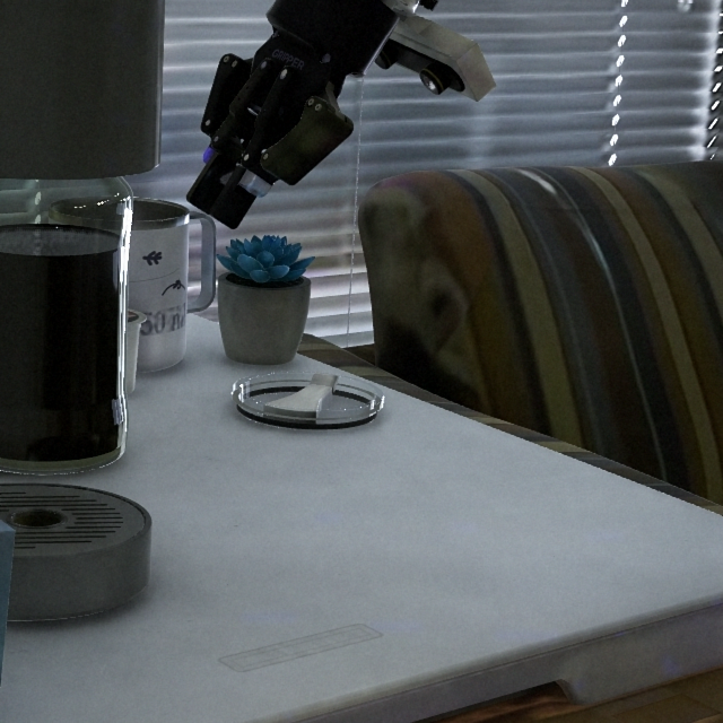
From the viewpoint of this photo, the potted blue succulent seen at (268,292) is 1.3 meters away.
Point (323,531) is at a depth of 1.1 meters.
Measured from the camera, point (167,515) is 1.1 meters away.
